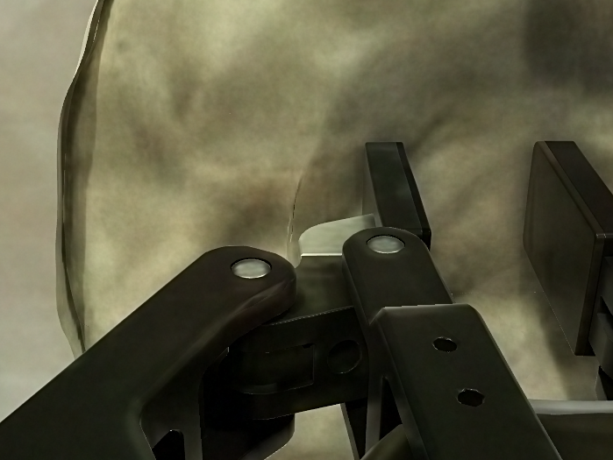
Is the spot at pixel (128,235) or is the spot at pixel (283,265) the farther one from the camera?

spot at pixel (128,235)

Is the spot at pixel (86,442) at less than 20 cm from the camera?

Yes

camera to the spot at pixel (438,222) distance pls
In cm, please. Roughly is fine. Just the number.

18

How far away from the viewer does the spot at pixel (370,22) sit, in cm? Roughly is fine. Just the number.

16

